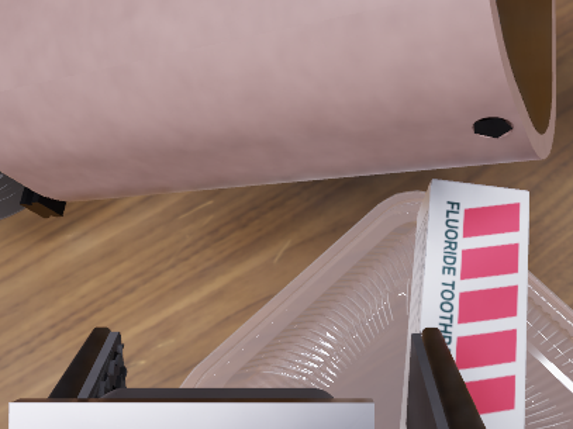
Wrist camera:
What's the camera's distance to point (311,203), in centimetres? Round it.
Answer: 37 centimetres from the camera.
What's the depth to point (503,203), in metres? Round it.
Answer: It's about 0.25 metres away.
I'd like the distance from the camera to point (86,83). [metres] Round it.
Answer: The depth is 0.12 metres.
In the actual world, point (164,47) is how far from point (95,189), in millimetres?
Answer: It's about 42 millimetres.
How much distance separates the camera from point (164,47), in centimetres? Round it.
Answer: Maybe 11 centimetres.
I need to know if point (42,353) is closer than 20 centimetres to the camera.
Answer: no
